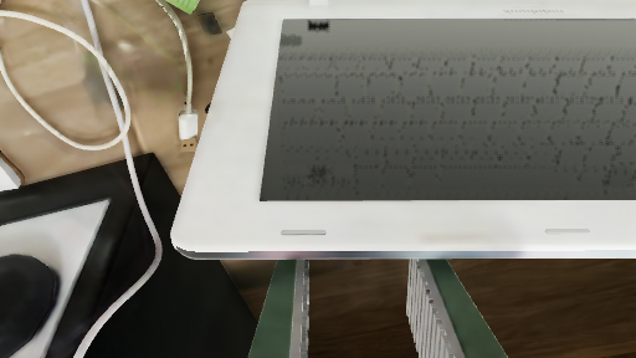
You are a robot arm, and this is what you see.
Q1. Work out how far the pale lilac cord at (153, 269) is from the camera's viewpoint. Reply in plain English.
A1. About 30.4 centimetres.

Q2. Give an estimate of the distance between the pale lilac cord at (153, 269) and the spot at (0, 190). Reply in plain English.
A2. About 17.5 centimetres apart.

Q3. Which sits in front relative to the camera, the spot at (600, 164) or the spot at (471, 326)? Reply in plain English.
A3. Pretty sure it's the spot at (471, 326).

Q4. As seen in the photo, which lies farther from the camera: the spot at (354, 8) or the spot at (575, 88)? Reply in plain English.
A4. The spot at (354, 8) is deeper.

